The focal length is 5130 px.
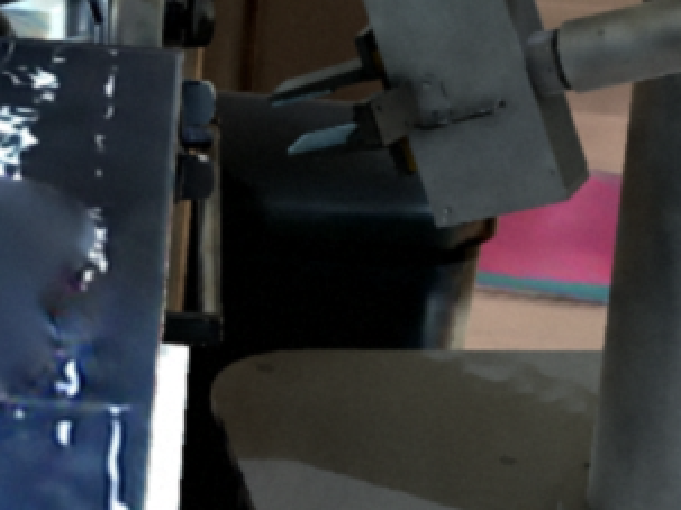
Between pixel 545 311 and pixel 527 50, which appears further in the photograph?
pixel 545 311

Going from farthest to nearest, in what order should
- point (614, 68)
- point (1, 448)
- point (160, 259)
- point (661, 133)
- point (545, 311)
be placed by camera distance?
point (545, 311) > point (661, 133) > point (614, 68) > point (160, 259) > point (1, 448)

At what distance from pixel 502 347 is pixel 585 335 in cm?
8.4

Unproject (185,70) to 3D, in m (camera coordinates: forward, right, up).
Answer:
(3.359, -0.102, 0.121)

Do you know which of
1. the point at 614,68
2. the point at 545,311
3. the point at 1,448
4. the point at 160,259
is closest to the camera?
the point at 1,448

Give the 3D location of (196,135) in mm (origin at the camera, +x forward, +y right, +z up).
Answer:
(2979, -84, 69)

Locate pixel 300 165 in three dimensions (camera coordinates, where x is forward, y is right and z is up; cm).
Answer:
(364.9, -2.9, 6.4)

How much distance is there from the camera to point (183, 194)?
2.930 metres

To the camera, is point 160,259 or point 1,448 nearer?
point 1,448

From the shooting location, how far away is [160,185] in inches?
102.23

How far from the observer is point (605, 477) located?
3149 mm

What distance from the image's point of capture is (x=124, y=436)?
231.2 cm

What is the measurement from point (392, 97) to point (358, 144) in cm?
5.5

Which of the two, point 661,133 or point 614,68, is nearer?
point 614,68

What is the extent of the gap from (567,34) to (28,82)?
33.2 cm

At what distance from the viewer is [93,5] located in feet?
9.621

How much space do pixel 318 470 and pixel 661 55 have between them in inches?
19.23

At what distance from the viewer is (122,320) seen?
2434 mm

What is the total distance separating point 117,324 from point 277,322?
123.2cm

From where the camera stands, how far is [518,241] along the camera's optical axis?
4.699 metres

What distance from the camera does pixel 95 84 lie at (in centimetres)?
272.2

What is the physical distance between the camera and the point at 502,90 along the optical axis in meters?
2.887

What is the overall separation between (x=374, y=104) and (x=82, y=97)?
0.238 meters
